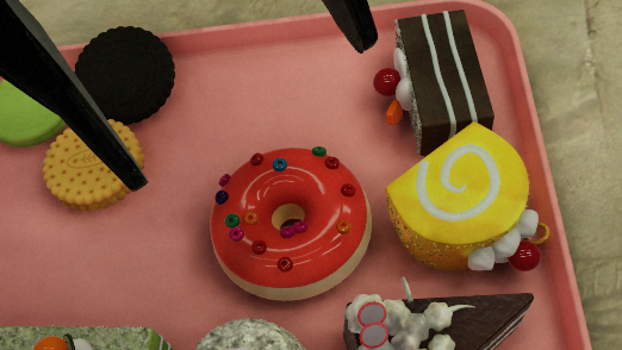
Could you tell me how far apart the point at <553, 255> and the brown chocolate cake slice at <459, 337> really are?
6.3 cm

Compare the depth of the point at <228, 141> and the brown chocolate cake slice at <459, 337>; which is closer to the camera?
the brown chocolate cake slice at <459, 337>

So how far away from us is the yellow dessert at <453, 201> in this picture?
31.5 cm

i need the depth for the round red pastry at <241, 197>
33.4 cm

The dark striped chocolate cake at <424, 69> — depth?
35.7 cm

how far between the point at <66, 293> and the point at <602, 161>
25.0 cm

the depth at the point at <553, 255>?
32.3 cm

What's the camera depth reading for the point at <470, 18>?
39.3 cm

